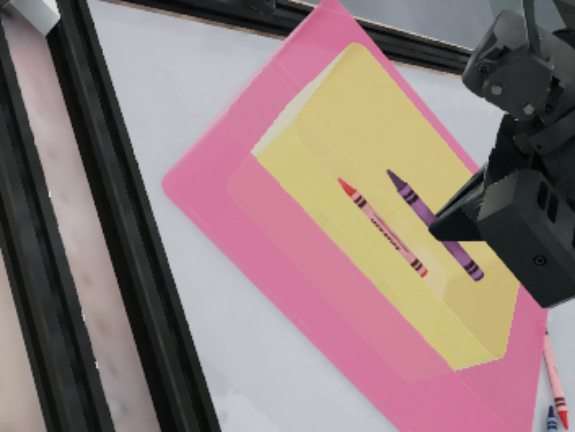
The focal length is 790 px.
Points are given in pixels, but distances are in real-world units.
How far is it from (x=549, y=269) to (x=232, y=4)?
283mm

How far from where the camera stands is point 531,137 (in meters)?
0.400

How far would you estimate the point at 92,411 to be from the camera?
33.2 cm

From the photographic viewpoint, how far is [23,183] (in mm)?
360

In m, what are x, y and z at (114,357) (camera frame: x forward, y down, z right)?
(0.374, 0.067, -0.081)

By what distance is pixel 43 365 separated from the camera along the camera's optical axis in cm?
33.7

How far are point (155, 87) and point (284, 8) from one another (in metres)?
0.152

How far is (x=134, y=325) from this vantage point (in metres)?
0.381

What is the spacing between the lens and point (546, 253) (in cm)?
35.9

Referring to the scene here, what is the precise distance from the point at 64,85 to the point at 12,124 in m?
0.054

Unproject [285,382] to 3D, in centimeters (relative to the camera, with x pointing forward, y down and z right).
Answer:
(43.8, 9.2, -0.1)

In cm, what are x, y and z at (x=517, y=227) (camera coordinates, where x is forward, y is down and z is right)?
(35.7, 0.5, 10.5)

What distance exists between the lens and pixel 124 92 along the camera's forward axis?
17.81 inches

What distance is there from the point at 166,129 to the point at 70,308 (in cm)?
15.2

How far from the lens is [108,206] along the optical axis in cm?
39.9

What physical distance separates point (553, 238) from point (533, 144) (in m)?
0.065

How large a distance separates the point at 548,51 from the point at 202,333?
9.09 inches

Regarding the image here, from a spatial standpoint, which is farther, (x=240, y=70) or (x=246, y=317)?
(x=240, y=70)

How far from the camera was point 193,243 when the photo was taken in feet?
1.432
